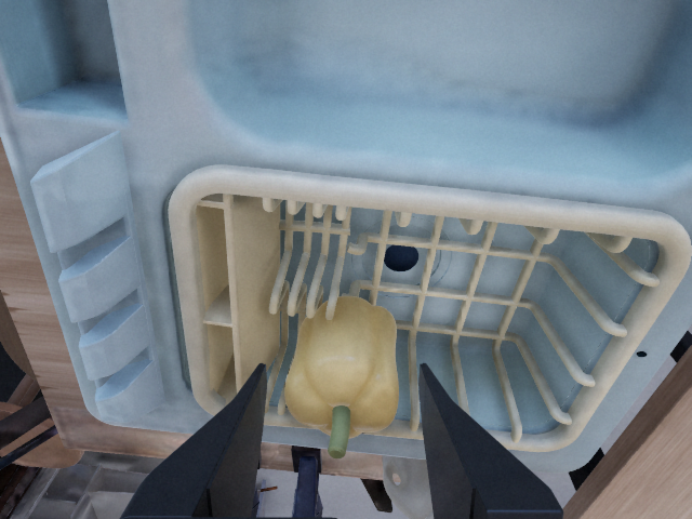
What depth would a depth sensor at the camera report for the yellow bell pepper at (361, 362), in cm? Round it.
approx. 17 cm
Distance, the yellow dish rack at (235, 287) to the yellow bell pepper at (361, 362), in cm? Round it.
approx. 6 cm
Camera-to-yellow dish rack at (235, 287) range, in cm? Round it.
approx. 17 cm
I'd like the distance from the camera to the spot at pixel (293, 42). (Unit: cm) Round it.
approx. 17 cm
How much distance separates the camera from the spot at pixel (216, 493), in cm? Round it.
approx. 13 cm
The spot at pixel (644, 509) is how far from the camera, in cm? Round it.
approx. 43 cm
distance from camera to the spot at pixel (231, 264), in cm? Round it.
approx. 16 cm
